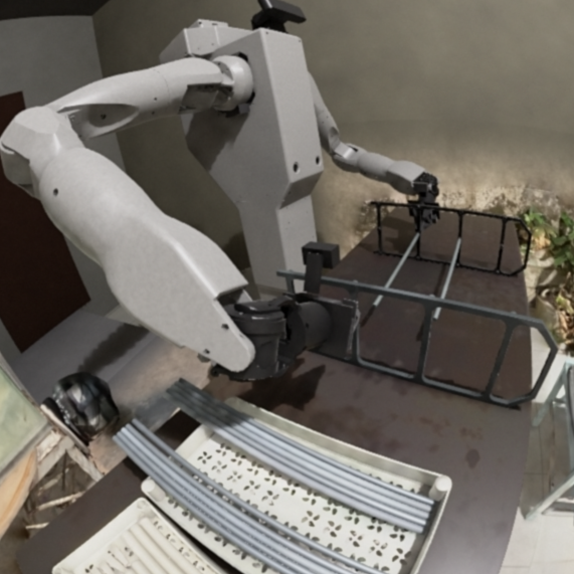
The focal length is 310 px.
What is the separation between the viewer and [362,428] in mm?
443

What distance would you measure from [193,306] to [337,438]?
324 millimetres

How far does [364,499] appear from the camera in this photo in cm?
26.8

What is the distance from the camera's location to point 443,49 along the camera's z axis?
46.74 inches

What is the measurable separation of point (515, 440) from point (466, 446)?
0.285 ft

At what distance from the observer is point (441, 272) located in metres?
0.820

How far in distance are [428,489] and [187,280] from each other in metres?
0.339

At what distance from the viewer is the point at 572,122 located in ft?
3.375

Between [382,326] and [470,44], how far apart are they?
1.653m

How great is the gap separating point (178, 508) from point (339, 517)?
0.190m

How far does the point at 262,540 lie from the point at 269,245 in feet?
2.547

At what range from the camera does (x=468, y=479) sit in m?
0.324

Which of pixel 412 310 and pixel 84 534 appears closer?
pixel 84 534

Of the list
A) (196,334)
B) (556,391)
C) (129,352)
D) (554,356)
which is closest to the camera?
(196,334)

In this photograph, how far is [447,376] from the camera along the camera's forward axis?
500mm

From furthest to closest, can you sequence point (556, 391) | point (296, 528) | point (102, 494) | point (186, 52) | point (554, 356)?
point (556, 391) → point (186, 52) → point (102, 494) → point (554, 356) → point (296, 528)

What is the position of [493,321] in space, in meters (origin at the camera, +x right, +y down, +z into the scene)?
(0.473, 0.073, 0.601)

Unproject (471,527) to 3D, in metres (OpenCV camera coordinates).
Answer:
(0.243, 0.300, 0.261)

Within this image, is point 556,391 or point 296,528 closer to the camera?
point 296,528

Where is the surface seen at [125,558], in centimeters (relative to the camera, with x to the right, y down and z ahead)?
(-19.6, 33.7, 24.1)

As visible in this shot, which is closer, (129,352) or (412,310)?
(412,310)

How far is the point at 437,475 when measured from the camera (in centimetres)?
26.0

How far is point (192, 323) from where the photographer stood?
25.7 cm
